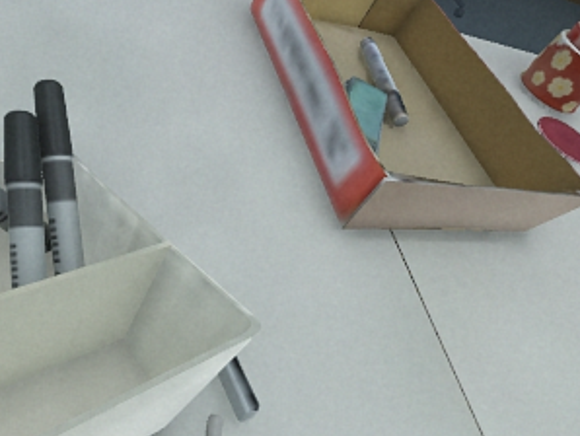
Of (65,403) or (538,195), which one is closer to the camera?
(65,403)

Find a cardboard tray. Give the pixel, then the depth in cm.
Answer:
(475, 154), 59.9 cm

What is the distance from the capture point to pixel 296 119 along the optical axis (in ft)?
1.627

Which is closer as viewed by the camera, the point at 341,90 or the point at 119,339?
the point at 119,339

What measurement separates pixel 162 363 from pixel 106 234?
76 millimetres

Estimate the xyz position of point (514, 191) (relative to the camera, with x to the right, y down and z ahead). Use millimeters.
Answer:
(176, -19, 442)

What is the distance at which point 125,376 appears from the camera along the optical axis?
258mm

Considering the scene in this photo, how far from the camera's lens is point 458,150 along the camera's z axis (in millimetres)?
592

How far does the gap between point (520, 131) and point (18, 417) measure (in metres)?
0.523

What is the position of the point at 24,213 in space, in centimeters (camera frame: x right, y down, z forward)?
(-13.7, -0.2, 23.3)

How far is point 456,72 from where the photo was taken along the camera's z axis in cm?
62.5

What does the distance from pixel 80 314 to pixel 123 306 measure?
0.087 ft

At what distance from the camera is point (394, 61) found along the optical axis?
0.670 m

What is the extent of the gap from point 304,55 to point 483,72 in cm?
22.0

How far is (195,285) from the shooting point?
20.3 cm

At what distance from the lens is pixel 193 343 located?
0.216m

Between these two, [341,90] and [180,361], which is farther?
[341,90]

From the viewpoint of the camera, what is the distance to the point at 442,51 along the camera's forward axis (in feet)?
2.111
